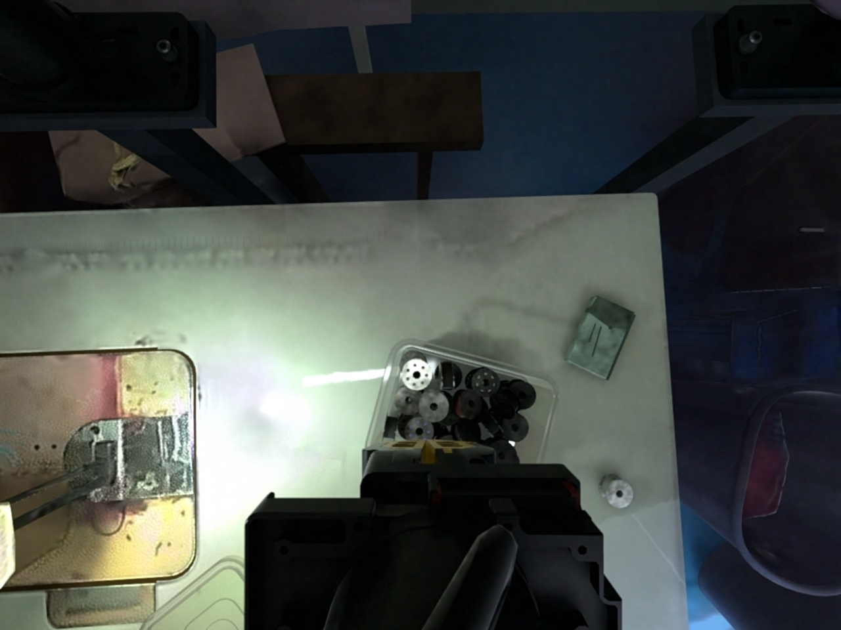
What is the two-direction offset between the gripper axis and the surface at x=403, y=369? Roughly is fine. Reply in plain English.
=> It's 2 cm to the left and 5 cm up in the gripper's frame.
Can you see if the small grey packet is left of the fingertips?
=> No.
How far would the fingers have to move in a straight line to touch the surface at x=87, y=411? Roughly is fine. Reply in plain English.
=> About 27 cm straight-line.
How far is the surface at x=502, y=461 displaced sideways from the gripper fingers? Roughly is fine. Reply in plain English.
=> 5 cm to the right.
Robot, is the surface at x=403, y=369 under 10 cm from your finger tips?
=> Yes.
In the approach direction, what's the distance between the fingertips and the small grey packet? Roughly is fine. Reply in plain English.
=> Approx. 4 cm.
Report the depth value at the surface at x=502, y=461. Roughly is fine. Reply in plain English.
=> 19 cm from the camera.
